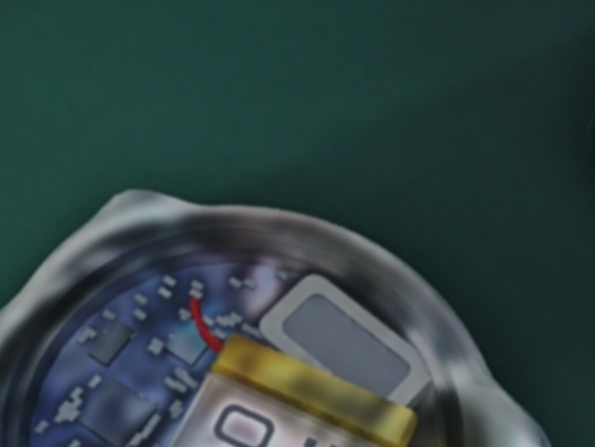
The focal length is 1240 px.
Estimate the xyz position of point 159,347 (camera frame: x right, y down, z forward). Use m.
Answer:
(-0.012, 0.011, 0.108)

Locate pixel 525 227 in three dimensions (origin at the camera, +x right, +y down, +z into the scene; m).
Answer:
(0.023, 0.000, 0.125)

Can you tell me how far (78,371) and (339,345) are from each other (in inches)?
0.89

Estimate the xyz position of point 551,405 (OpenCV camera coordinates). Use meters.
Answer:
(0.023, 0.017, 0.115)

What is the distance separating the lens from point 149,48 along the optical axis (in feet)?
0.45

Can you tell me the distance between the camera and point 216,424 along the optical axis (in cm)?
10.1

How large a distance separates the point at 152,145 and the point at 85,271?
24 millimetres

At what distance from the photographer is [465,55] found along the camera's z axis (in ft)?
0.45

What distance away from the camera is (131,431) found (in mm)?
103

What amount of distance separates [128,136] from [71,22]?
1.7cm

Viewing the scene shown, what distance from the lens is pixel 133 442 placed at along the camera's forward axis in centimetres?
10.3

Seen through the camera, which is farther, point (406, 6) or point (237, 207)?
point (406, 6)

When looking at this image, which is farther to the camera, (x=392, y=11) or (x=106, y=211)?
(x=392, y=11)

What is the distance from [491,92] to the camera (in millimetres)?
134

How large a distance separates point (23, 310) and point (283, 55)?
4.5 centimetres

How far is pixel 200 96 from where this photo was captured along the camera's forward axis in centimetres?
13.2

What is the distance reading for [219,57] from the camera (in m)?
0.14

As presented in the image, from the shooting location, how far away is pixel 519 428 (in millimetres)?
103

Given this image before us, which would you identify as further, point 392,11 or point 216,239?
point 392,11
